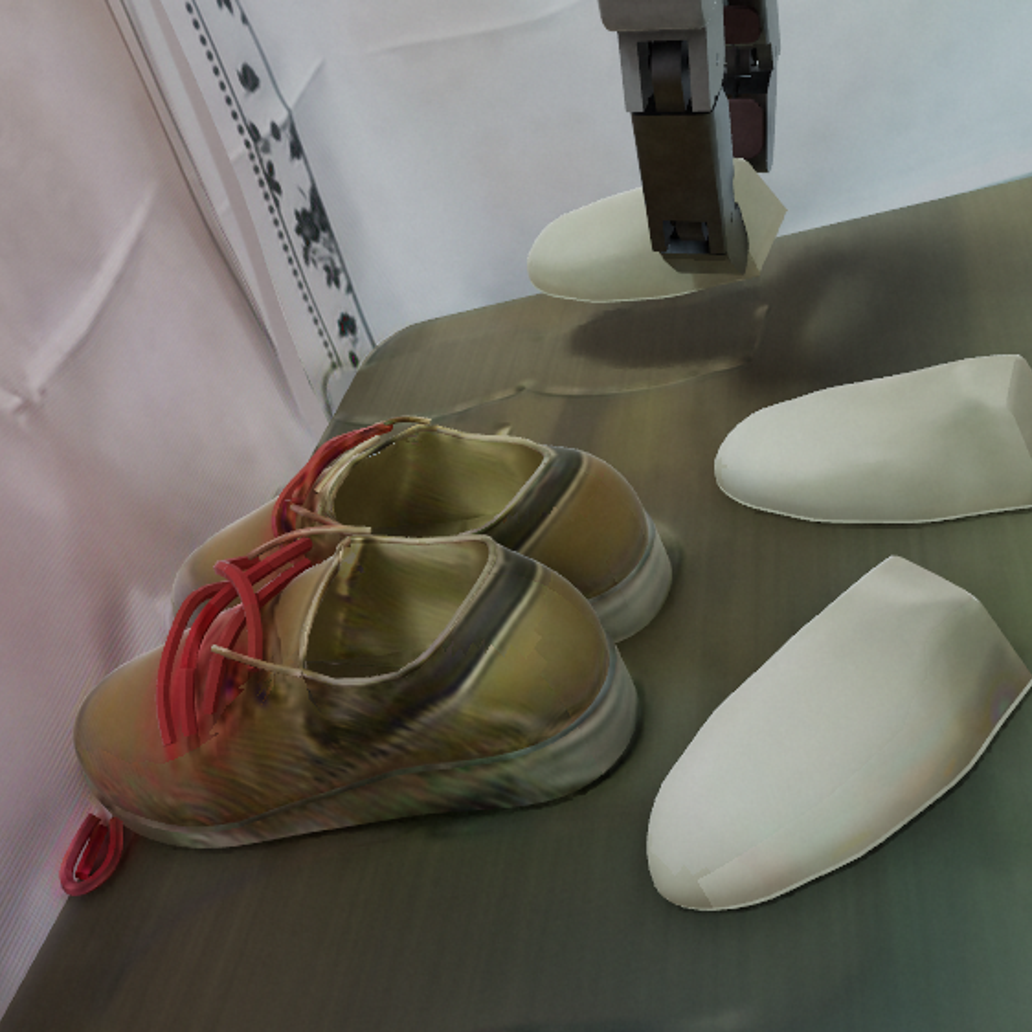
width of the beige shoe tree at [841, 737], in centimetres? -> approx. 7.0 cm
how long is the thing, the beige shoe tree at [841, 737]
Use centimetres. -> approx. 14.6 cm
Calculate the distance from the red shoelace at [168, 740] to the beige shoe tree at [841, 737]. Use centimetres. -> approx. 25.2 cm
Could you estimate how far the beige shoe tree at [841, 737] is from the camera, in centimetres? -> approx. 38.1 cm
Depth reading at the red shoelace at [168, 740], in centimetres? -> approx. 45.1 cm
